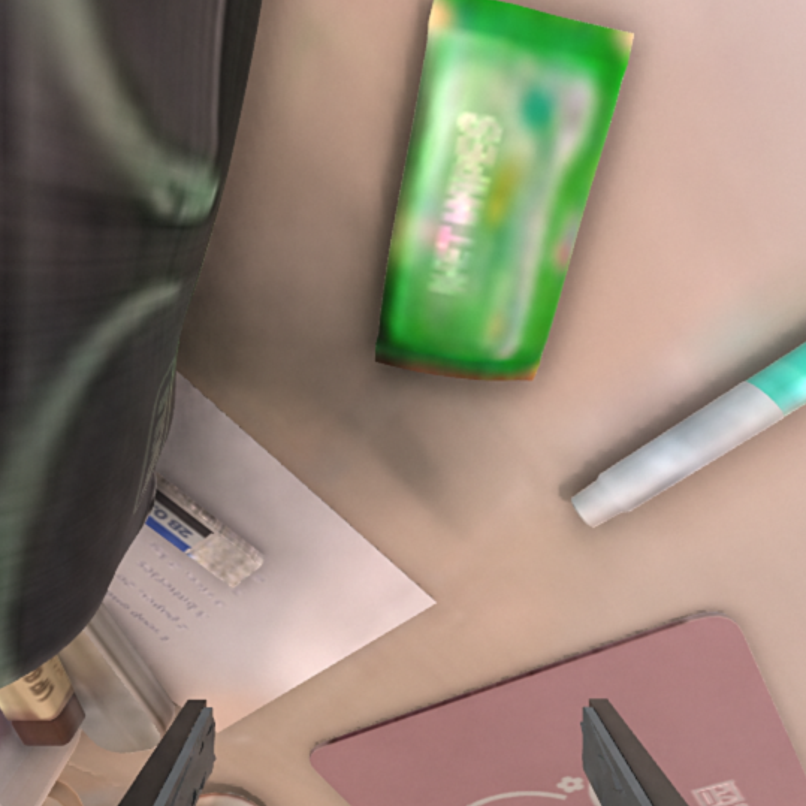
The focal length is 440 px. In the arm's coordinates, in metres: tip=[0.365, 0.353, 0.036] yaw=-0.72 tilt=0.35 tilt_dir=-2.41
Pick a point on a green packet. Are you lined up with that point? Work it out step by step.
Green packet: at (512, 175)
Going straight down, the gripper lands at: (399, 519)
Gap right in the picture ≈ 0.027 m
Gap up in the picture ≈ 0.124 m
Picture right, in the arm's axes = (cos(yaw), sin(yaw)) = (cos(-0.72), sin(-0.72)) = (0.752, -0.659)
Picture up, in the arm's axes = (-sin(yaw), cos(yaw)) = (0.659, 0.752)
Move = gap right · picture right + gap up · picture up = 0.027 · (0.752, -0.659) + 0.124 · (0.659, 0.752) = (0.102, 0.075) m
Target = tip + move = (0.365, 0.353) + (0.102, 0.075) = (0.467, 0.428) m
Distance to move = √(0.102² + 0.075²) = 0.127 m
Lined up (within 0.02 m)? 0.127 ≥ 0.02, so no
